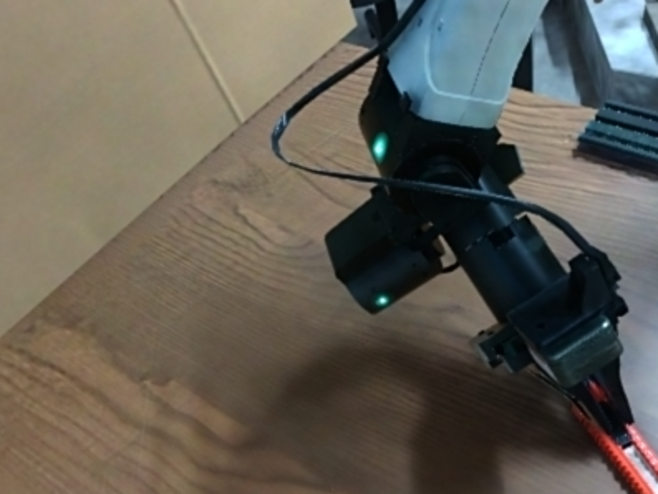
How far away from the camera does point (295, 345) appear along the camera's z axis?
1.945ft

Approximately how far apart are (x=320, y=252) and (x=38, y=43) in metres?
0.295

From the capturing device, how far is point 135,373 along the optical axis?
0.614 meters

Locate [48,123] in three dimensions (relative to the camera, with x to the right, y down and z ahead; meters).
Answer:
(-0.247, -0.108, 0.649)

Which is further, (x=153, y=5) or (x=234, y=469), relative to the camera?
(x=153, y=5)

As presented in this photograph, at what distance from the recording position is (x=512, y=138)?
2.291 feet

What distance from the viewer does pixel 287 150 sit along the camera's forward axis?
0.768 meters

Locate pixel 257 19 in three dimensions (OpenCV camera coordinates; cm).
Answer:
(-7.5, -24.1, 77.3)

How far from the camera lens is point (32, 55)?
618mm

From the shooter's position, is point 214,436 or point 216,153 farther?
point 216,153

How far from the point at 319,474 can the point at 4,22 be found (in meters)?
0.435

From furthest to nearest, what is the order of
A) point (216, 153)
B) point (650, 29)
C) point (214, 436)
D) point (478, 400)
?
1. point (650, 29)
2. point (216, 153)
3. point (214, 436)
4. point (478, 400)

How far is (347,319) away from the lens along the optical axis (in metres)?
0.598

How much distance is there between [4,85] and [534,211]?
460mm

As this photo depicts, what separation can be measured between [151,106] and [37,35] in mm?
129

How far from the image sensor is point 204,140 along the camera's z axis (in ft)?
2.559

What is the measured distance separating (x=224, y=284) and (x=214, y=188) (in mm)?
137

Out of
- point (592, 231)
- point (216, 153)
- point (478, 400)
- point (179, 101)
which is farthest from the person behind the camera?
point (216, 153)

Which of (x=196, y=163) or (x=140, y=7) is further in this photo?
(x=196, y=163)

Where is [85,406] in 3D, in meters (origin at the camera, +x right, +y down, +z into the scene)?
(-0.205, 0.136, 0.603)

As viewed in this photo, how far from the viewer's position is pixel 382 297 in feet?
1.595

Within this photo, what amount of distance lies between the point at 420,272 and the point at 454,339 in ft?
0.354

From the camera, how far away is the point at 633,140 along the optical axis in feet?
2.078
